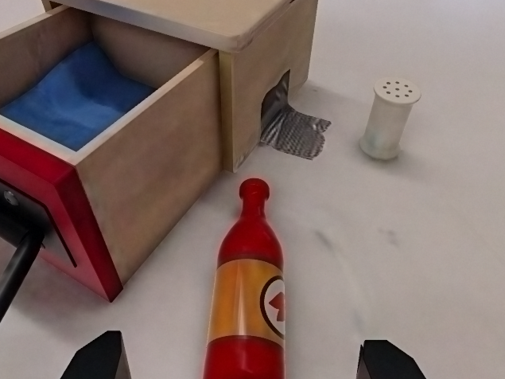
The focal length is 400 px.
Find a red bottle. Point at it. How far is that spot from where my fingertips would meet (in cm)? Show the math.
Where the fingertips would meet: at (243, 370), depth ~ 9.8 cm
Red bottle: at (234, 369), depth ~ 14.9 cm
Ahead = object depth - fingertip depth = 14.9 - 9.8 = 5.1 cm
Right of the fingertips ~ -0.4 cm
Down from the fingertips ~ 2.8 cm
Straight-line distance = sqrt(ahead**2 + right**2 + down**2) = sqrt(5.1**2 + (-0.4)**2 + 2.8**2) = 5.8 cm
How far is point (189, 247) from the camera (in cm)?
22.6
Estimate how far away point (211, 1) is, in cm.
21.8
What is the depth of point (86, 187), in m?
0.157
